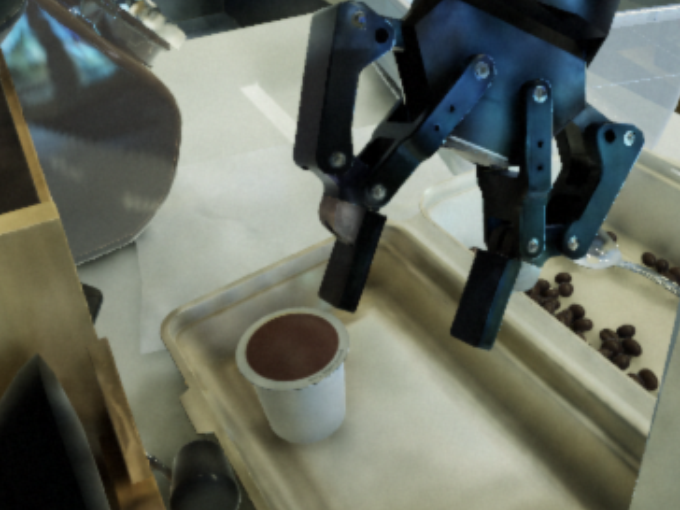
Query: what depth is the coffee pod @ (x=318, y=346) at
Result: approximately 0.327 m
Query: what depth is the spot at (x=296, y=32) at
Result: approximately 0.789 m
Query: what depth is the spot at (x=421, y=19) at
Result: approximately 0.261 m
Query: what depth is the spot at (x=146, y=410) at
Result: approximately 0.373 m
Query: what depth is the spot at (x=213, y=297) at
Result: approximately 0.390 m
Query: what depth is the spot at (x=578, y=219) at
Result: approximately 0.297 m
